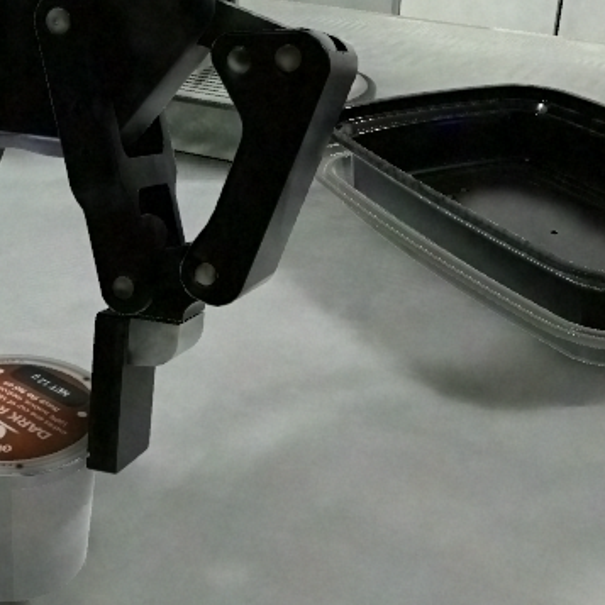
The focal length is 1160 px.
In the real scene, the clear lid at <602, 346> and the spot at <139, 75> are separated by 22.2 centimetres, point to point.
Of the pair the spot at <283, 180> and the clear lid at <602, 346>, the one farther out is the clear lid at <602, 346>.
In this image, the depth of the spot at <353, 458> is roughly 36.6 centimetres.
The straight-line distance between the spot at <109, 239> and the spot at <278, 404> is 15.7 centimetres.
In this image, the depth of the spot at <109, 239> is roughly 24.6 centimetres.
